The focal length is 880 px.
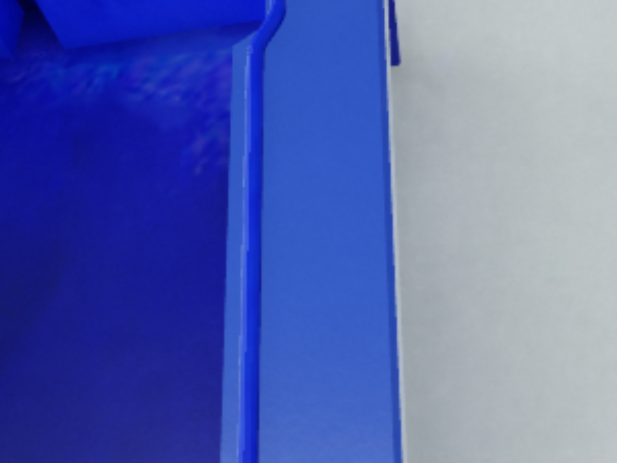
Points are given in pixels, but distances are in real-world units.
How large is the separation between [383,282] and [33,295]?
19.7 cm

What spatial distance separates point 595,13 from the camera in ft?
1.000

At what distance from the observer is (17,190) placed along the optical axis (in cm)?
28.4

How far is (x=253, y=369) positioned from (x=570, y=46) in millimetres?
242

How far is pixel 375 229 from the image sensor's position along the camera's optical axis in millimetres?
96

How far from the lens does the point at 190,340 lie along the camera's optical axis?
0.825 ft

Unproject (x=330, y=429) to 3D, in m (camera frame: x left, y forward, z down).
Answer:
(-0.002, 0.087, 0.020)

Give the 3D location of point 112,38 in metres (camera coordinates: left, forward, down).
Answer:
(0.066, 0.301, -0.064)

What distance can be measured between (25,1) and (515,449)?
0.721ft

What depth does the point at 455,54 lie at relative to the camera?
30.7cm

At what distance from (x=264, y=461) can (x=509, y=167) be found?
0.215 meters

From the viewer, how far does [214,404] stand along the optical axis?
24.2 centimetres

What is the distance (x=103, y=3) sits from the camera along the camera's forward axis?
0.945 ft

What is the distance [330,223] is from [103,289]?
17.9cm

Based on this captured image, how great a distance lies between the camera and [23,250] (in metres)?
0.274

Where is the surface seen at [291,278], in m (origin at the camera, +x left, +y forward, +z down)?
(0.002, 0.095, 0.005)

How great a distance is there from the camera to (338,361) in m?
0.090

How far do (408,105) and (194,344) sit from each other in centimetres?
11.2
